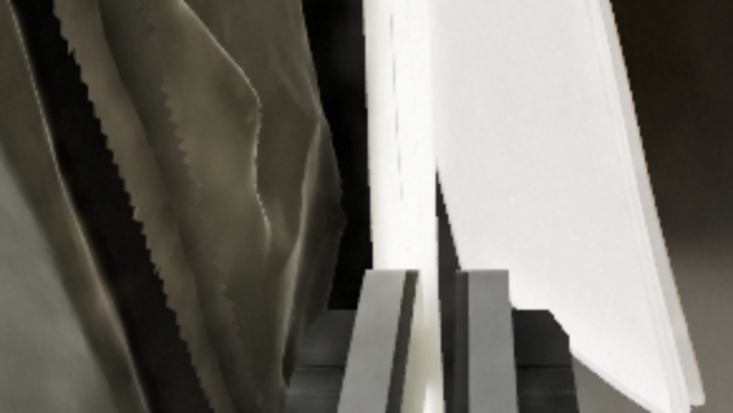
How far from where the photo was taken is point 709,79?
0.18 metres

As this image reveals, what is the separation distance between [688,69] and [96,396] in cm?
14.3

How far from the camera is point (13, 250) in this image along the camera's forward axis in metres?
0.19

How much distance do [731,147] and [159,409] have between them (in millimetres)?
151

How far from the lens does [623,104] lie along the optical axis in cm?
11.8

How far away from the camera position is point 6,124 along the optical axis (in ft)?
0.58

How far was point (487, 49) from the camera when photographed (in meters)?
0.18

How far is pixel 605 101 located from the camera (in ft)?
0.39

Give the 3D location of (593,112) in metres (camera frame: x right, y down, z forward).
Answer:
(0.030, -0.012, 0.124)

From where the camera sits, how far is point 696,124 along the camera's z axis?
189 millimetres

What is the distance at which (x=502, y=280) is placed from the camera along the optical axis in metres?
0.12

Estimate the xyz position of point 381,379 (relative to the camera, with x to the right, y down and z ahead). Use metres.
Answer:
(0.002, 0.019, 0.102)

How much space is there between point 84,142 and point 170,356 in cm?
6.0

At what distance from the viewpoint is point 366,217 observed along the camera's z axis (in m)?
0.44

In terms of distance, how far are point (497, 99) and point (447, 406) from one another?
236 millimetres

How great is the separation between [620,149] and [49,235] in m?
0.12

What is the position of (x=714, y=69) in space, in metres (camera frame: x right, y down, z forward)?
(0.067, -0.026, 0.179)
